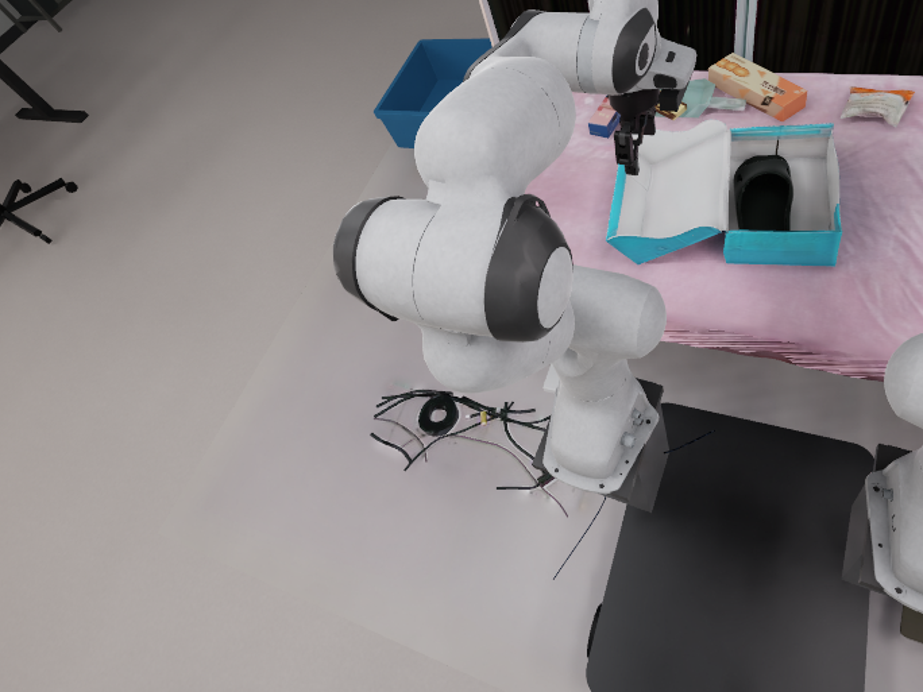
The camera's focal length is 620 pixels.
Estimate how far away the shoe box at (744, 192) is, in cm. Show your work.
Real span ≈ 42.9 cm
Opposite edges: (614, 191), (839, 194)
Span in the image = √((839 - 614)² + (194 - 191)²) = 225 px
Distance from the camera = focal length × real span / span in the image = 620 × 42.9 / 225 = 118.2 cm
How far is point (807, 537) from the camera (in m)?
1.40
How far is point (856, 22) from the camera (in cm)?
158.6
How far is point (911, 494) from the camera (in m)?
0.81
